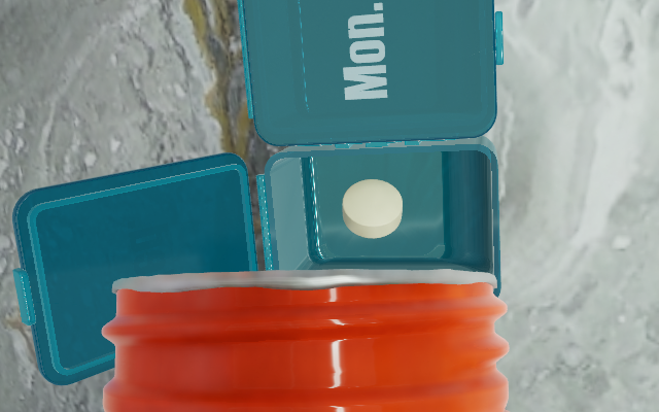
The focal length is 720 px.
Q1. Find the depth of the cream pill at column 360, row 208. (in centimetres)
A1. 12.9

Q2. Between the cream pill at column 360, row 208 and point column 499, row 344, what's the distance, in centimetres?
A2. 6.1

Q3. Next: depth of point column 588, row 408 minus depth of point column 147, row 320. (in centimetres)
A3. 7.7

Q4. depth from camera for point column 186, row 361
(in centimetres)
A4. 6.2

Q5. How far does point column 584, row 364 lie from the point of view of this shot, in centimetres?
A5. 13.9

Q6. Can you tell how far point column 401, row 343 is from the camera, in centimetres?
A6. 6.2

